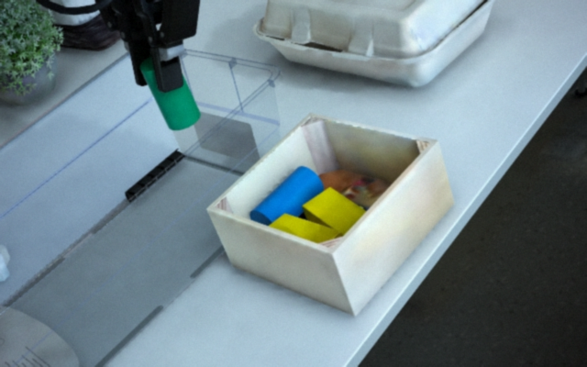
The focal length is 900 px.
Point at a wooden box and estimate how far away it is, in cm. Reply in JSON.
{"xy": [324, 147], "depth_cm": 76.2}
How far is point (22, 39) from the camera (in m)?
1.055
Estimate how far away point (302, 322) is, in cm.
65.5
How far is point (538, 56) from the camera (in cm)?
83.5
